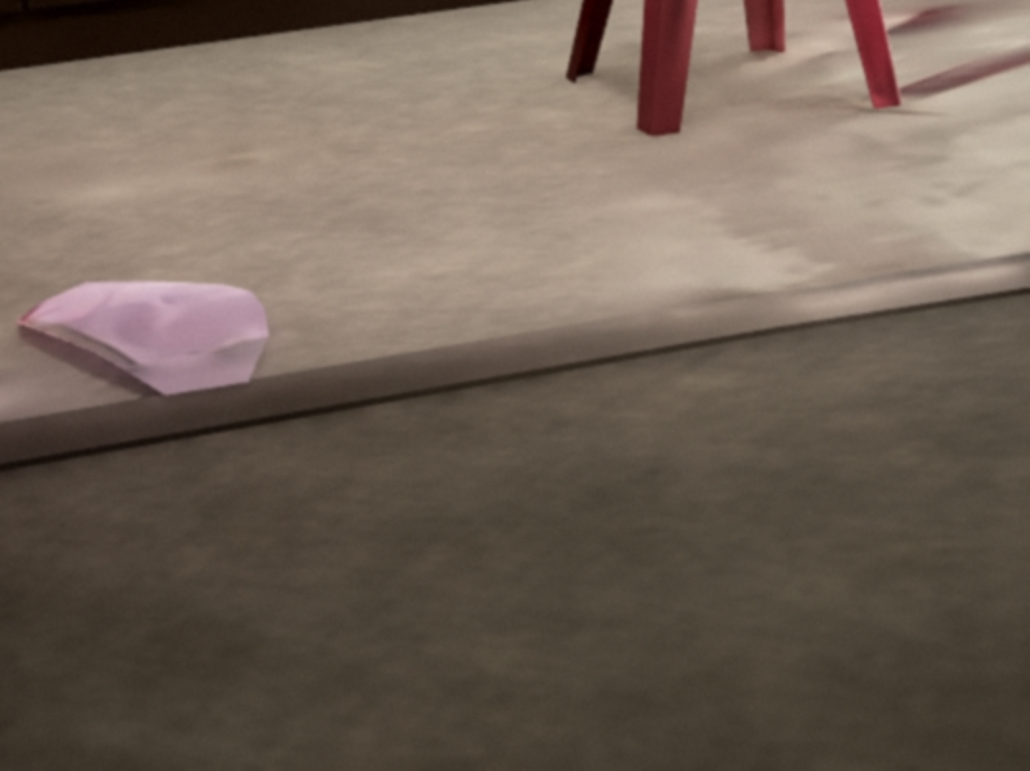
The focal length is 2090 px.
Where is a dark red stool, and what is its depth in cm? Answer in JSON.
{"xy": [663, 74], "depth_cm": 296.1}
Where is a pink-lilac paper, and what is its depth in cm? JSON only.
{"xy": [227, 346], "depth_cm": 227.9}
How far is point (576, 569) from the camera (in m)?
1.805
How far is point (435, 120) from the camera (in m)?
3.109
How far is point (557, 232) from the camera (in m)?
2.617
